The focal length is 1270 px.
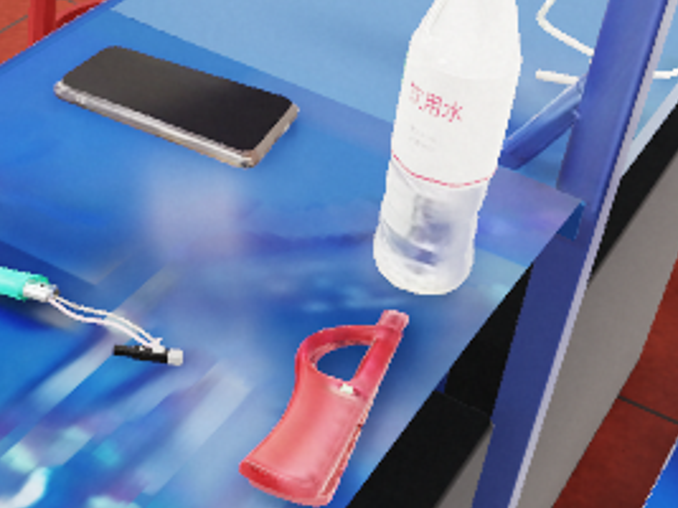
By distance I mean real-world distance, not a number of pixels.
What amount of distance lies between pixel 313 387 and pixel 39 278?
6.93 inches

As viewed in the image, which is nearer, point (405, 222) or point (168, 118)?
point (405, 222)

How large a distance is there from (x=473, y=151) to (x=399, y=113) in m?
0.05

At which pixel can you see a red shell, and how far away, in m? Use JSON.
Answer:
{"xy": [298, 458], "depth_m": 0.620}

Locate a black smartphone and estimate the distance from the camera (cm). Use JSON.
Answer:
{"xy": [252, 120], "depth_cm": 86.8}

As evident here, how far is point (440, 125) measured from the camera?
68.7cm

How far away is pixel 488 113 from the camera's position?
683 mm

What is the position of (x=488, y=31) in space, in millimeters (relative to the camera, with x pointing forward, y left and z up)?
(662, -76, 112)

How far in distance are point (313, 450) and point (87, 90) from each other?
359 millimetres

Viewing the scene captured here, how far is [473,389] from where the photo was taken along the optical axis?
1072 millimetres

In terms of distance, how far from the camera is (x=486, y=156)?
2.304 feet

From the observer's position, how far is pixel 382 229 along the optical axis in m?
0.75

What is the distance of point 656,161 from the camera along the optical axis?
127.7 centimetres

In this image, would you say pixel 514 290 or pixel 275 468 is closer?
pixel 275 468

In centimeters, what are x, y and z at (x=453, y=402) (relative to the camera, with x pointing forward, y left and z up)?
(97.7, -8.9, -11.5)

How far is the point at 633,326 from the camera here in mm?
1595

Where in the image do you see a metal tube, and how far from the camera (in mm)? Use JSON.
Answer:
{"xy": [13, 285], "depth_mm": 712}

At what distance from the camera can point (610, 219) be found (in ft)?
3.91

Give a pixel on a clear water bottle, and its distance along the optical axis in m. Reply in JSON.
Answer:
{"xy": [443, 59], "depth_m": 0.670}

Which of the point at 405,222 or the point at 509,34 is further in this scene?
the point at 405,222

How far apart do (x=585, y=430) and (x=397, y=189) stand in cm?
94.1
